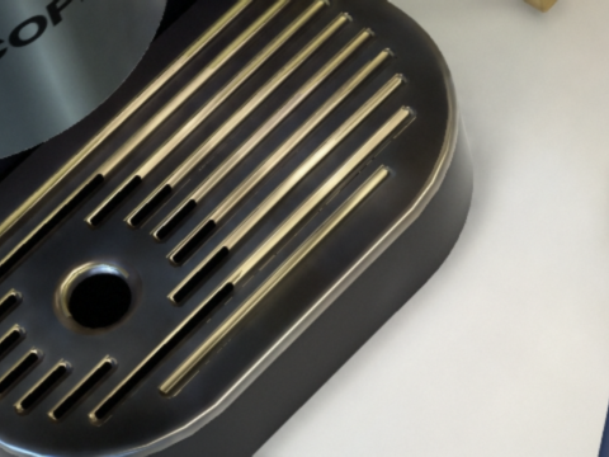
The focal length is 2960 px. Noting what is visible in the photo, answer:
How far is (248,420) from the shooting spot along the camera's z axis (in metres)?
0.94

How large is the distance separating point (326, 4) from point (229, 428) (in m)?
0.15

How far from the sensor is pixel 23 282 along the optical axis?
0.96 metres

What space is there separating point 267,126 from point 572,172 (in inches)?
4.14

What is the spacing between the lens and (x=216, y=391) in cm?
92.1

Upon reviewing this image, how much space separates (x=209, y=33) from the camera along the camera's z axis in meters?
1.00

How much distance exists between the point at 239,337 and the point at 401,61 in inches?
4.43

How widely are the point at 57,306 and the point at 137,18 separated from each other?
0.619 ft

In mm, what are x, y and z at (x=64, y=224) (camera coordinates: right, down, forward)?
(-78, -1, 965)

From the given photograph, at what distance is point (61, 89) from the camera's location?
0.77 m

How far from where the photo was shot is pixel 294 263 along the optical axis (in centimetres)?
94.3

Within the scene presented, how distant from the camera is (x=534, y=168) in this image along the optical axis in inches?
39.20

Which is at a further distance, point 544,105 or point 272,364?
point 544,105

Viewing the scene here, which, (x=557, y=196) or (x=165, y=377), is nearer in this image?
(x=165, y=377)

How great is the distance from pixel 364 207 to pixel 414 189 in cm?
1.7

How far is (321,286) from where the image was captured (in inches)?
36.79

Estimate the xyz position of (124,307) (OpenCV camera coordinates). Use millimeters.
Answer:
(-57, 25, 949)

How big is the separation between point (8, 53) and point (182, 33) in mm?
251

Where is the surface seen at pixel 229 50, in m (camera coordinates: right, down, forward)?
(-0.025, -0.060, 0.991)

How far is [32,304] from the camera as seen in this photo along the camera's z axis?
951mm
